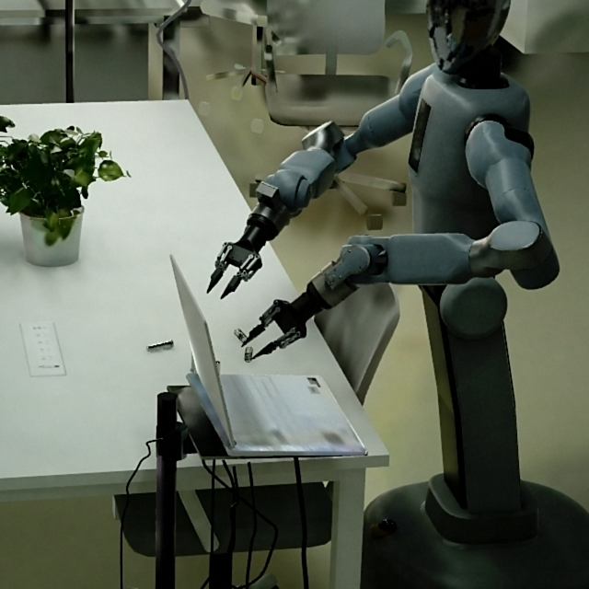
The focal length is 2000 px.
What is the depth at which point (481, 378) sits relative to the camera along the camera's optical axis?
14.113ft

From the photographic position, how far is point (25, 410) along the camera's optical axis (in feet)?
12.829

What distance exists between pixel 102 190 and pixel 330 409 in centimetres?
175.8

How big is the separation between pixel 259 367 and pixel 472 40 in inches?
31.54

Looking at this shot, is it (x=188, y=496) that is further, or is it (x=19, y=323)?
(x=19, y=323)

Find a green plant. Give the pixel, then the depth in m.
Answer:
(52,221), 4.595 m

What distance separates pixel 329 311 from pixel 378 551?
55.7cm

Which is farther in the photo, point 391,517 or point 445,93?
point 391,517

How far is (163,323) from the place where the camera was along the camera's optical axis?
4360 mm

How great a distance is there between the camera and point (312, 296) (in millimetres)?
3921

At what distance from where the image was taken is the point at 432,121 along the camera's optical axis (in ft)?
13.523

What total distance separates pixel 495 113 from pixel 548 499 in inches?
41.75

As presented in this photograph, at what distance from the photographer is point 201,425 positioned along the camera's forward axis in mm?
3532

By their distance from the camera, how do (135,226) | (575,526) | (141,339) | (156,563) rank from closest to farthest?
1. (156,563)
2. (141,339)
3. (575,526)
4. (135,226)

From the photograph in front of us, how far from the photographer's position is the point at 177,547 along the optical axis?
159.47 inches

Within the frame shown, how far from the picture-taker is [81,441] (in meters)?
3.790

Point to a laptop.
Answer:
[299, 415]

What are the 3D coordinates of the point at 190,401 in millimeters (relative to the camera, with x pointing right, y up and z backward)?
(-190, -195, -3636)

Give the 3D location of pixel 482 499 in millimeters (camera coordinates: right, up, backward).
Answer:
(415, -451, -4410)
